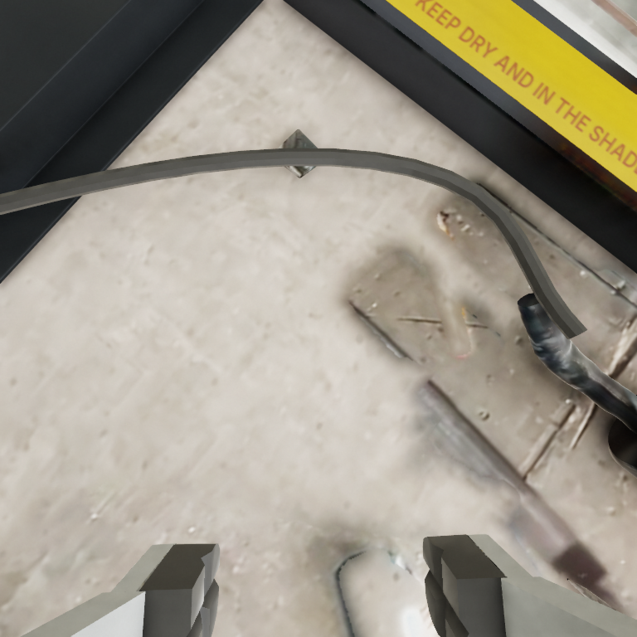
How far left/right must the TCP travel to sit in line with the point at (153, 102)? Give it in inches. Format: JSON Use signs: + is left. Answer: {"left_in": 3.6}
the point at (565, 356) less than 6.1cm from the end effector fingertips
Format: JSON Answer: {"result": false}
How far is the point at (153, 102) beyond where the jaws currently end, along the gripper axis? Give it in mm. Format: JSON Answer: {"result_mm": 69}
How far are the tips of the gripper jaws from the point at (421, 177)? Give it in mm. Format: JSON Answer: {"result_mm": 150}
